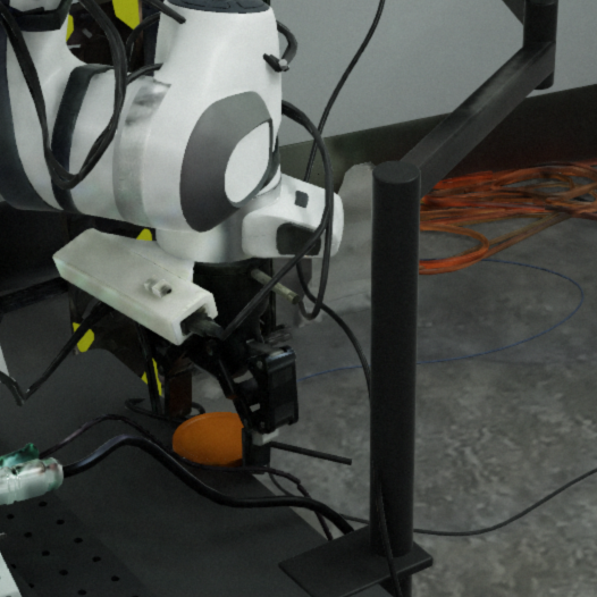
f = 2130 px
[request] Estimate how far from the lens the point at (299, 5) is.
[A] 1.72 m
[B] 3.39 m
[reply] B
[request] Estimate the camera's range to the point at (150, 287).
[A] 2.71 m
[B] 1.41 m
[reply] B
[request] depth from camera for the point at (213, 410)
[A] 3.12 m
[B] 5.96 m
[reply] A
[request] What depth would a depth sensor at the camera report for the point at (151, 516)?
[A] 1.00 m
[B] 2.21 m
[C] 1.49 m
[reply] C
[request] Estimate the distance between the camera and the point at (135, 455).
[A] 1.56 m
[B] 3.37 m
[reply] A
[request] Is the point at (296, 292) further away from the camera than the point at (0, 38)?
[A] No
[B] Yes
[reply] B
